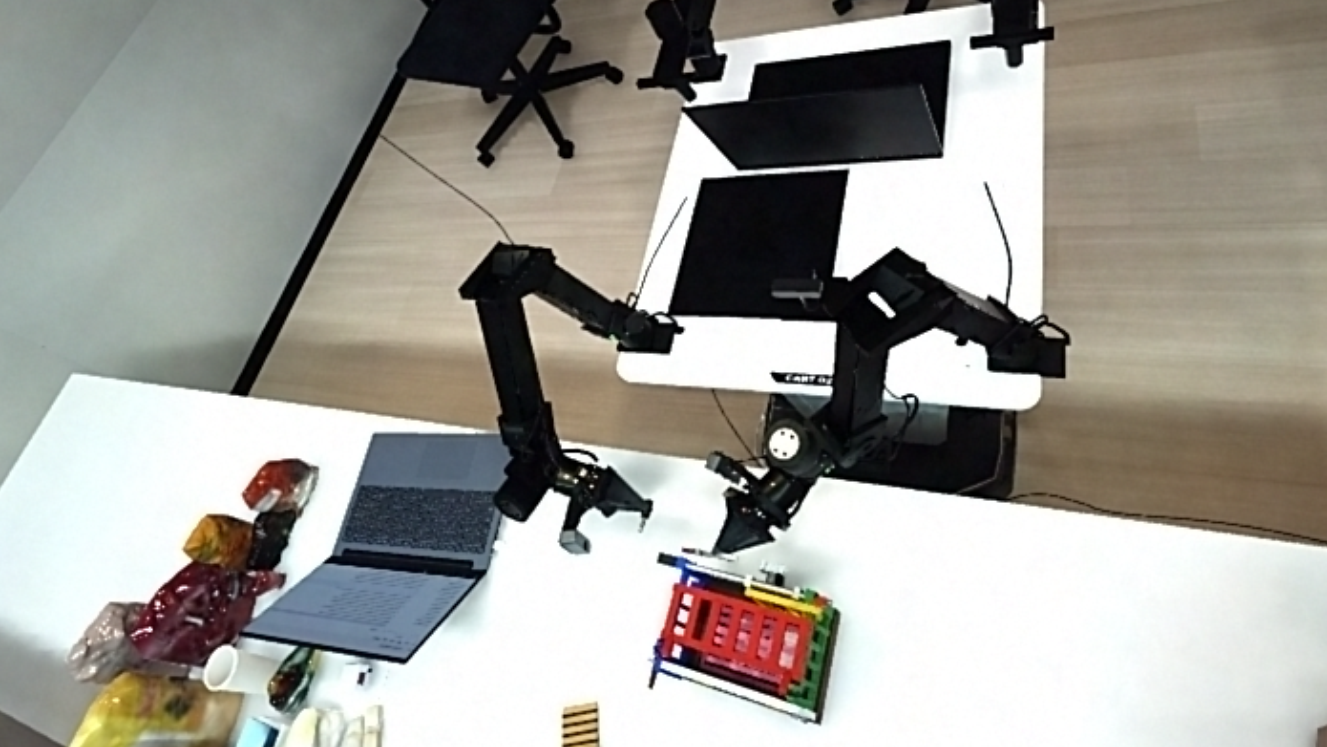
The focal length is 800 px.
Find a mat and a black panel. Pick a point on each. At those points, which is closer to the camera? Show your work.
Mat: pixel (757, 213), depth ≈ 148.7 cm
Black panel: pixel (795, 106), depth ≈ 126.6 cm
Compare the depths: 126.6 < 148.7
Closer: black panel
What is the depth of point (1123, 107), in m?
2.142
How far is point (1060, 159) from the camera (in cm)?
213.8
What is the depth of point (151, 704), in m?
1.249
